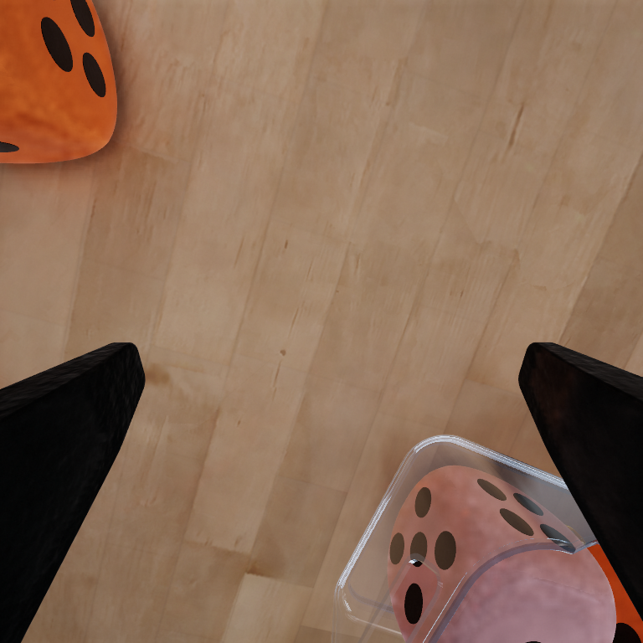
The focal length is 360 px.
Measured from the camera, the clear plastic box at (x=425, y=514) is 16.8 centimetres away.
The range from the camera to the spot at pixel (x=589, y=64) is 19.1 centimetres.
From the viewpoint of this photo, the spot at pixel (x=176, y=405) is 22.0 centimetres away.
